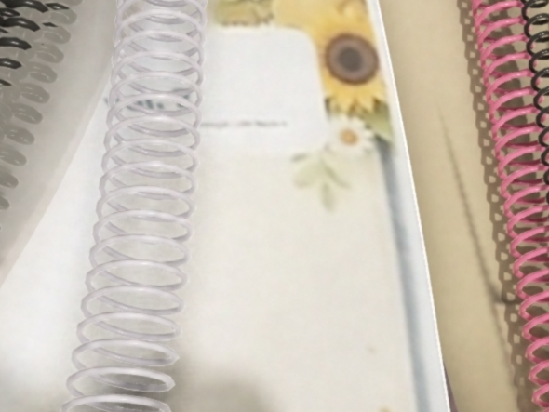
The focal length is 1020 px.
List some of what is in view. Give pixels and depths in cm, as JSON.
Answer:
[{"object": "long pink coil", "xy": [507, 5], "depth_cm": 29.9}]

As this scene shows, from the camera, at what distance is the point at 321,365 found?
241 mm

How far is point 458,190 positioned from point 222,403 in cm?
9.9

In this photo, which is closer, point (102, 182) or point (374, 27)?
point (102, 182)

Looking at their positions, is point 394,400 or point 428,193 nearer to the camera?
point 394,400

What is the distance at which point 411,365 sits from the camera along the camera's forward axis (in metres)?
0.24

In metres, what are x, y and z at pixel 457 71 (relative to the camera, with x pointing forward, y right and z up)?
(0.307, 0.055, 0.041)

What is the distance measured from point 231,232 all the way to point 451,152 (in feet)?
0.26

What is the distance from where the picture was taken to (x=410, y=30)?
311mm

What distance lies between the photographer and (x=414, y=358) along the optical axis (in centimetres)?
24.5

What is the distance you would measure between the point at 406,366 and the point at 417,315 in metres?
0.01

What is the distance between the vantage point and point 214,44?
27.5cm

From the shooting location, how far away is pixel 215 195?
256 mm

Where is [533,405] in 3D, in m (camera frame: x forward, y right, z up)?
(0.265, 0.069, -0.053)

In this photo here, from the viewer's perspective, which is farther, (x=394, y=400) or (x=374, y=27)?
(x=374, y=27)

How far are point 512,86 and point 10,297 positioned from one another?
161mm

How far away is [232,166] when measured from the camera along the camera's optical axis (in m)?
0.26

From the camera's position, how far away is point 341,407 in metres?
0.24
